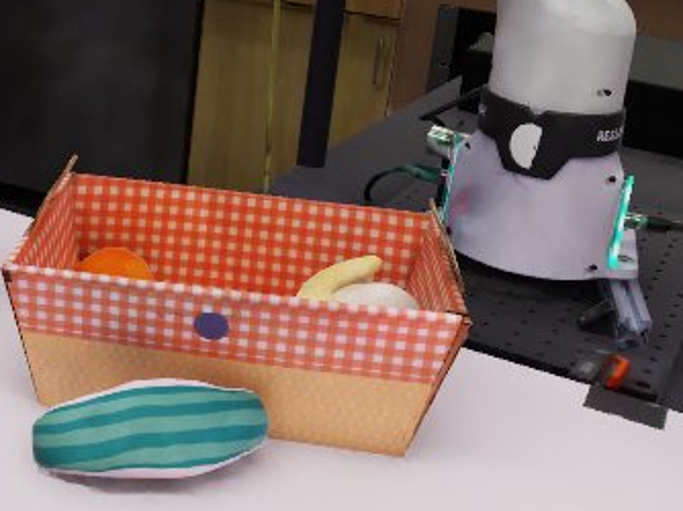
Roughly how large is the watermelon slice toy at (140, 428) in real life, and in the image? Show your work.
Real span ≈ 13.0 cm
Edges: (32, 428), (267, 428)
Apparent span = 267 - 32 = 235 px
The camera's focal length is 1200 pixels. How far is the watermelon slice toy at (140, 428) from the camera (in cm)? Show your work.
Distance = focal length × real span / apparent span = 1200 × 13.0 / 235 = 66.4 cm
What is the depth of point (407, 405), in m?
0.683
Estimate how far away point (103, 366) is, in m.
0.699
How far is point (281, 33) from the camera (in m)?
2.733
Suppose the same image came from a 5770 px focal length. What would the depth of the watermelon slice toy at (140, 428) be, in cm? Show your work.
Distance = focal length × real span / apparent span = 5770 × 13.0 / 235 = 319.2 cm
